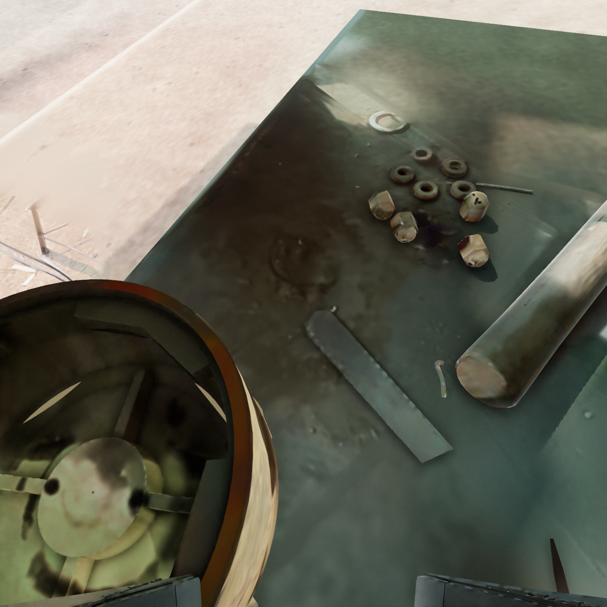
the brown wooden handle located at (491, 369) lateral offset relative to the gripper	9.6 cm right.
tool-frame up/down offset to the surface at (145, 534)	4.0 cm down.
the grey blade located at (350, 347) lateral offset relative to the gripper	2.9 cm right.
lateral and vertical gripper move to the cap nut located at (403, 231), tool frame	7.3 cm right and 7.7 cm up.
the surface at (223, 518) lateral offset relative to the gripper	2.2 cm left.
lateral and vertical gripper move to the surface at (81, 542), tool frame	7.8 cm left and 3.4 cm down.
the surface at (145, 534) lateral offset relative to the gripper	6.1 cm left.
